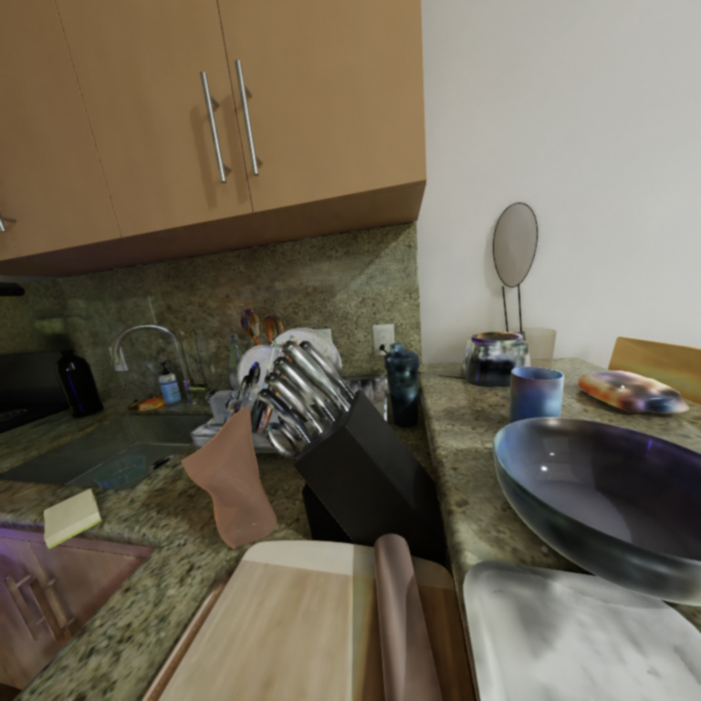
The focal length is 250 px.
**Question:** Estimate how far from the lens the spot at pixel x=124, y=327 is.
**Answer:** Around 111.4 centimetres.

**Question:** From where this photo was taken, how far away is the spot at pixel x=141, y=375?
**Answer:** Around 115.9 centimetres.

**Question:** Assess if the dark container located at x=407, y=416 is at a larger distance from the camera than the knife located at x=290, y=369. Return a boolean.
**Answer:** True

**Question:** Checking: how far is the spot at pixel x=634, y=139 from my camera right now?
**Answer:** Around 66.7 centimetres.

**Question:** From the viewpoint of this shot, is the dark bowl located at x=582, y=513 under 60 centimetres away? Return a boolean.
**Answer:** True

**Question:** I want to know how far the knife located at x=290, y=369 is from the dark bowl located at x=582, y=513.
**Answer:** Around 39.3 centimetres.

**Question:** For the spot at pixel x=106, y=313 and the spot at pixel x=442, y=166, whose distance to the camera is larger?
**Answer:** The spot at pixel x=106, y=313.

